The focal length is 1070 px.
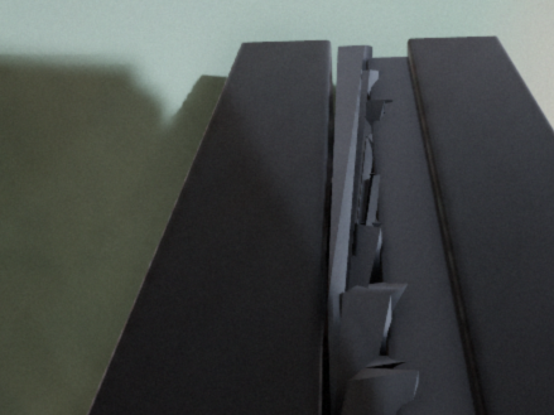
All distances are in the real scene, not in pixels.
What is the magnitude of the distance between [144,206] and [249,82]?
29 millimetres

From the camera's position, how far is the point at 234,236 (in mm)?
48

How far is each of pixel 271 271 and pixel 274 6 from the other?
6.3cm

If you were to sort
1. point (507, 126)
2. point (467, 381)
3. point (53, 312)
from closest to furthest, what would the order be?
point (467, 381) < point (507, 126) < point (53, 312)

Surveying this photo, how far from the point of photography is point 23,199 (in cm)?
8.6

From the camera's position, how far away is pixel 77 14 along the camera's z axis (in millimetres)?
88

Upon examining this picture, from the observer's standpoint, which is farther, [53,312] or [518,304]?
[53,312]

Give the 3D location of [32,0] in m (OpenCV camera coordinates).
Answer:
(-0.019, -0.016, 0.086)

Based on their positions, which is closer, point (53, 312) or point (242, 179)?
point (242, 179)

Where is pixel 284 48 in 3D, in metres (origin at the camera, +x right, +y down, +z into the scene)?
(0.001, -0.011, 0.075)

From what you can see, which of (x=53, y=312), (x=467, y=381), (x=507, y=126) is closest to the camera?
(x=467, y=381)

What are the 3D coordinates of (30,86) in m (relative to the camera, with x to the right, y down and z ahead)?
(-0.020, -0.010, 0.086)

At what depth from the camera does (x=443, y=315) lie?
42 millimetres

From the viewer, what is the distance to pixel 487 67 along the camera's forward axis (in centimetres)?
6.9

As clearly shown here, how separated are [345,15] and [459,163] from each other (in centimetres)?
5.9

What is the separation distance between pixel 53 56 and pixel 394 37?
0.140ft

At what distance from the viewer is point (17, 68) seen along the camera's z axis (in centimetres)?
8.5

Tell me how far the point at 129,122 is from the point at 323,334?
55 mm

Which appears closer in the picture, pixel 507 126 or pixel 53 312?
pixel 507 126

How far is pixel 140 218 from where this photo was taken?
0.094 metres

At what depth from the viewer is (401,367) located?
0.039 meters

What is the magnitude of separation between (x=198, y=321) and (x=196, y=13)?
0.060 m

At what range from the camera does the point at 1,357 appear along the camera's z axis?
8.5 centimetres
